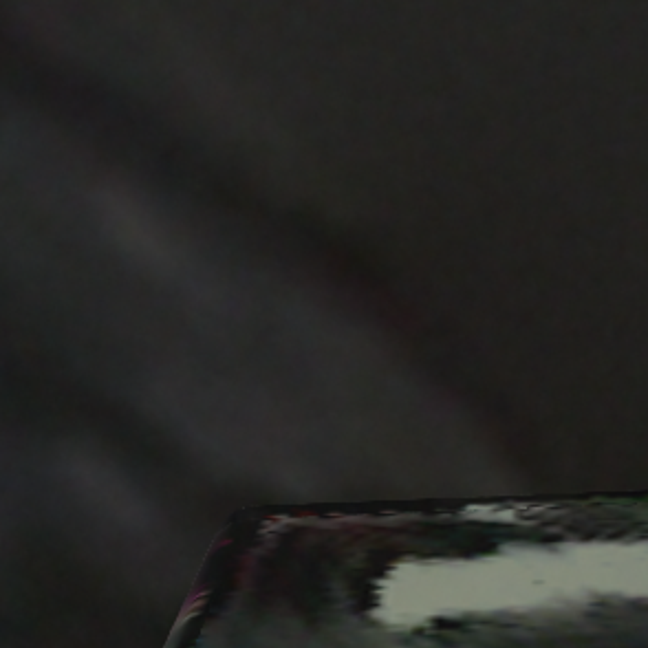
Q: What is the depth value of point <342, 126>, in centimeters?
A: Roughly 12.9 cm from the viewpoint.
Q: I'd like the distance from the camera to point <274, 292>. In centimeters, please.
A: 13.4 cm from the camera.
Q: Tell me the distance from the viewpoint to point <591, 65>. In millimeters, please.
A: That's 126 mm.
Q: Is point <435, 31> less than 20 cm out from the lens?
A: yep
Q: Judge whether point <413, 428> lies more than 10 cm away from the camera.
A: yep
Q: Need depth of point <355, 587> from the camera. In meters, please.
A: Approximately 0.117 m.
